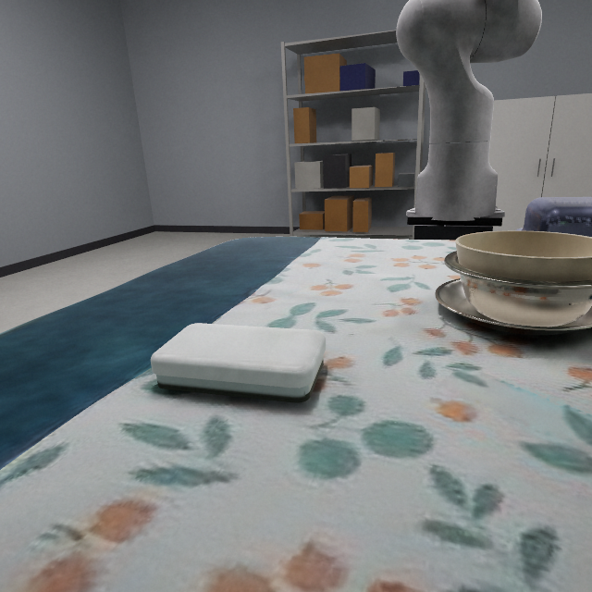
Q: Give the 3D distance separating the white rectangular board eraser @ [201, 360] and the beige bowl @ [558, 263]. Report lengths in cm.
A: 25
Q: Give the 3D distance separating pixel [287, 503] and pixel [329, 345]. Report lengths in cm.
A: 16
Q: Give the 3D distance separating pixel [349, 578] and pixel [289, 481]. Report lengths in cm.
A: 5
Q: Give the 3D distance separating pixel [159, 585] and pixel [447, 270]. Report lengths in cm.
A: 45
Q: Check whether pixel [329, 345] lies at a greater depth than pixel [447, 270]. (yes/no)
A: No.
